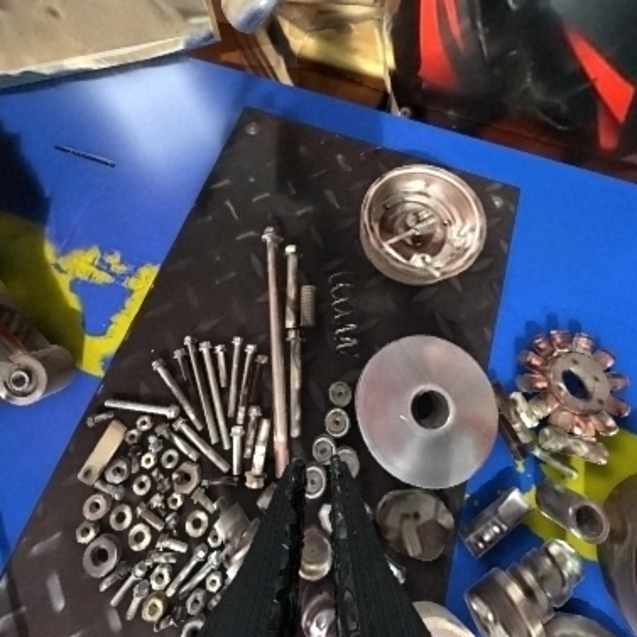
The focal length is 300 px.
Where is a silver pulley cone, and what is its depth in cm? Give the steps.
Position in the image: (462, 421)
Edges: (365, 443), (489, 380)
Size in the image = √((489 − 365)² + (443 − 380)²) = 139 px
Physical size ≈ 11.1 cm
Distance from the camera = focal length × physical size ÷ size in the image = 300 × 11.1 ÷ 139 = 24.0 cm
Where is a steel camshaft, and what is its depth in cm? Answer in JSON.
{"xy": [516, 629], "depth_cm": 19.2}
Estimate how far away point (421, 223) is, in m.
0.295
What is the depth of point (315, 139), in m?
0.336
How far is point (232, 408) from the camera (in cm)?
25.3
